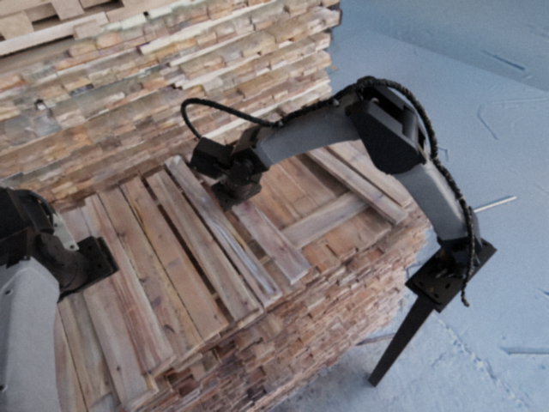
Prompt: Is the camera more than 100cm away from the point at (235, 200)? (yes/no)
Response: no

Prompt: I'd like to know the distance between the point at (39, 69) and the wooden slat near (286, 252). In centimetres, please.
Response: 63.0

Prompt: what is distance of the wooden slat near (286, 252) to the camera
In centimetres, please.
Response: 69.6

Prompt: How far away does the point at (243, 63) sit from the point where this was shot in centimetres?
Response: 92.8

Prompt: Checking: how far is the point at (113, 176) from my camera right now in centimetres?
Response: 93.9

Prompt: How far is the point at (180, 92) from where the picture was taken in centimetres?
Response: 87.2

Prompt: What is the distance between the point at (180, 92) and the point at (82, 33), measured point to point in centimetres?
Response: 26.2

